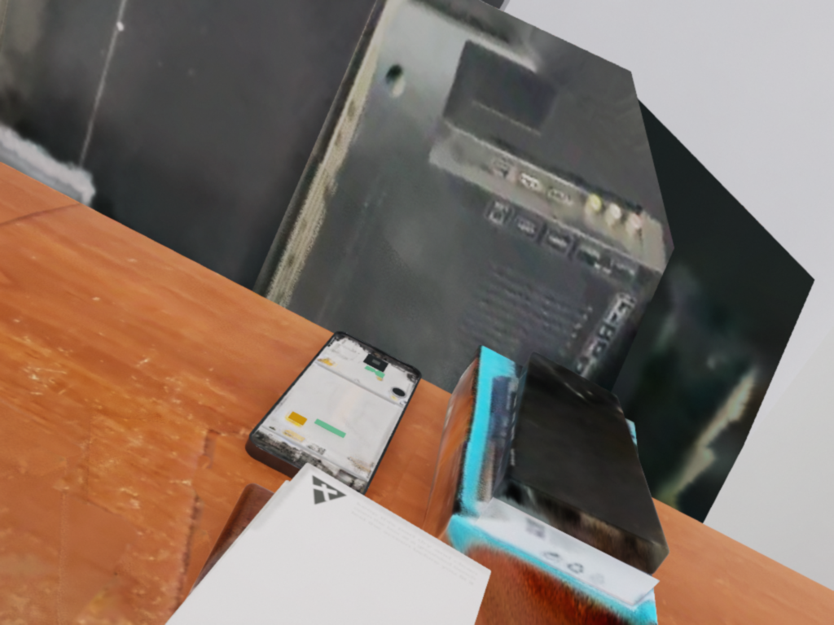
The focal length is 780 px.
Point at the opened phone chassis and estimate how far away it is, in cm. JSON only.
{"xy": [347, 391], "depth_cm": 47.1}
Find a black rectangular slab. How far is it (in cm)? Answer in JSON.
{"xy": [590, 456], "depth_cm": 40.3}
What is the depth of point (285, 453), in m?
0.393
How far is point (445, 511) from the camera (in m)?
0.357
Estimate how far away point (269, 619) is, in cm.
23.8
